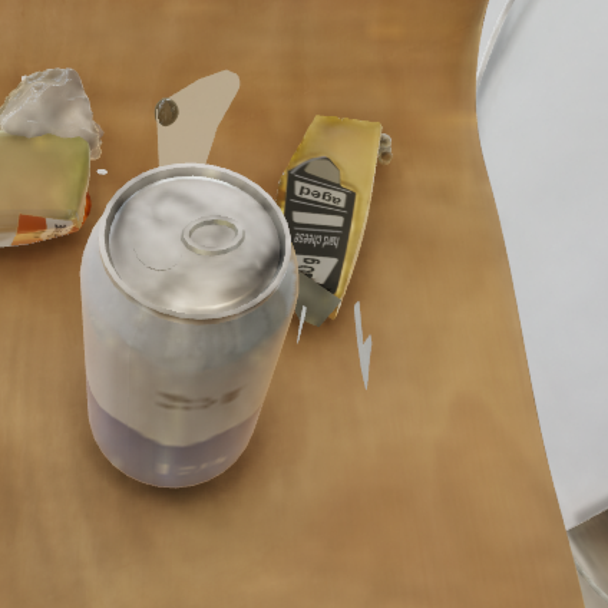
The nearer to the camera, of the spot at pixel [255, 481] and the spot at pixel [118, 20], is the spot at pixel [255, 481].
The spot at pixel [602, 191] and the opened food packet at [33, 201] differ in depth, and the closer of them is the opened food packet at [33, 201].
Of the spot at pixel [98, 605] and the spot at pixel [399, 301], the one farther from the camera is the spot at pixel [399, 301].
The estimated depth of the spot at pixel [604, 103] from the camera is 72 centimetres.
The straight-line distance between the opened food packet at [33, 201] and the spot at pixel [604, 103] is 55 centimetres.
